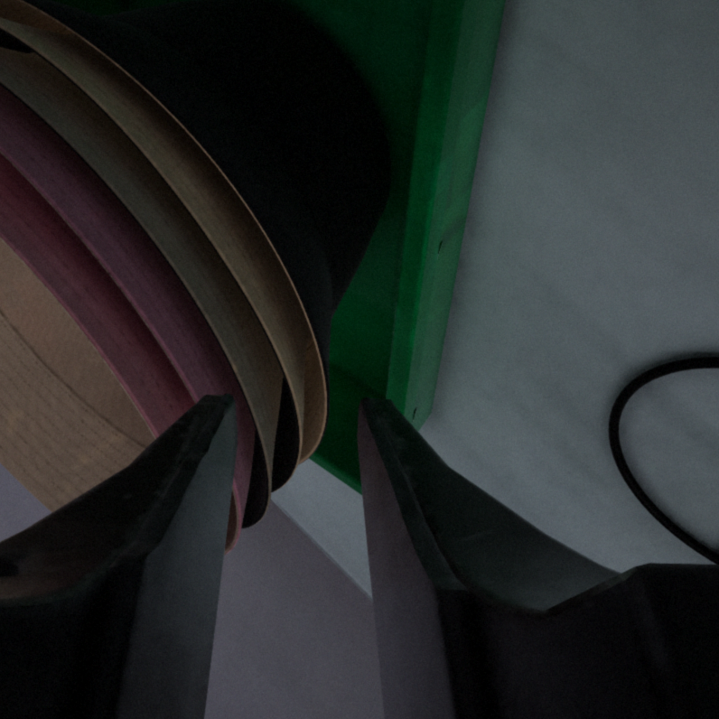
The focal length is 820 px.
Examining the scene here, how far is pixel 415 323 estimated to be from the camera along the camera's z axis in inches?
14.14

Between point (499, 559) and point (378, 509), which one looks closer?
point (499, 559)

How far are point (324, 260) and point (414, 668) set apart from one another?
0.245m

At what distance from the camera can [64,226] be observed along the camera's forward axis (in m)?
0.232

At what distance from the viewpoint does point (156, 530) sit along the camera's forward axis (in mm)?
85

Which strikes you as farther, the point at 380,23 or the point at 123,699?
the point at 380,23

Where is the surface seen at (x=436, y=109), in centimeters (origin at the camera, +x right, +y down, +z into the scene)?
(2.6, -8.4, 27.3)

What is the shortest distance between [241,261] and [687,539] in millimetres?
296

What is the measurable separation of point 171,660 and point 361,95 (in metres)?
0.305

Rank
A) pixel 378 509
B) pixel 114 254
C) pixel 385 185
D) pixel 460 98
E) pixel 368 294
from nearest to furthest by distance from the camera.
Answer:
pixel 378 509 → pixel 114 254 → pixel 460 98 → pixel 385 185 → pixel 368 294

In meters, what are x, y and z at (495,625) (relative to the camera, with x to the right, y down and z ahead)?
(0.009, 0.018, 0.059)

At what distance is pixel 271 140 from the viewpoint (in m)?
0.302

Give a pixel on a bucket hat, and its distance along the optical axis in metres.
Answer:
[272, 110], 0.308 metres

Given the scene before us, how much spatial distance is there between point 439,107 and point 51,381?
25.3cm

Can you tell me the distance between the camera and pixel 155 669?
83mm

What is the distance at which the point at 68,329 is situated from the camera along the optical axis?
41.8cm

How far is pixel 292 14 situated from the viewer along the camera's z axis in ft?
1.162

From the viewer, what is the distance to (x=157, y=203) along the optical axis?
24.7 cm
